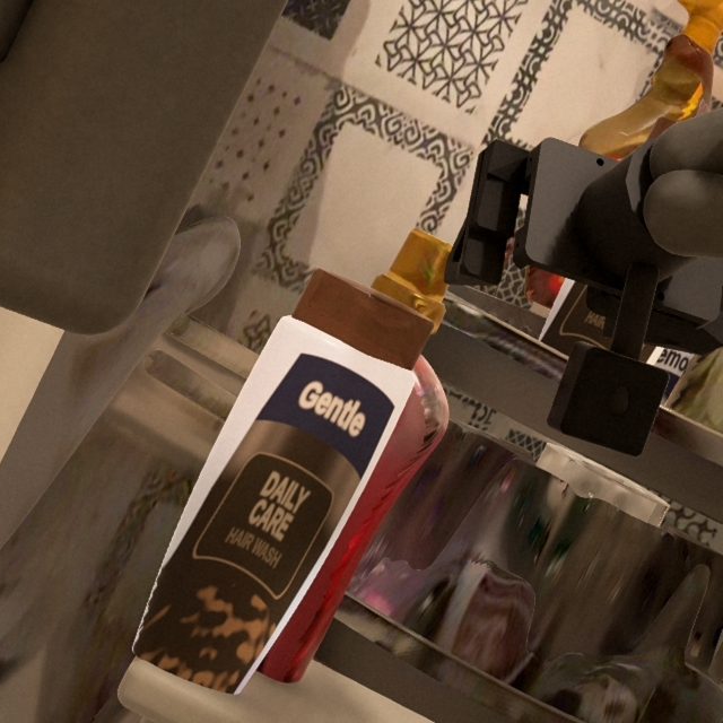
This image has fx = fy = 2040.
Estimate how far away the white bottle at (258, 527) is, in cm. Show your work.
Actual size ≈ 21.9 cm
Opposite edges: (183, 678), (377, 290)
Size in the image = √((377 − 183)² + (678 − 290)²) = 434 px
Distance = focal length × actual size ÷ size in the image = 2040 × 21.9 ÷ 434 = 102.9 cm
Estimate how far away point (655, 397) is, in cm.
91.5
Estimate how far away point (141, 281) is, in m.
0.75
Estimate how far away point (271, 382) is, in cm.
100.7
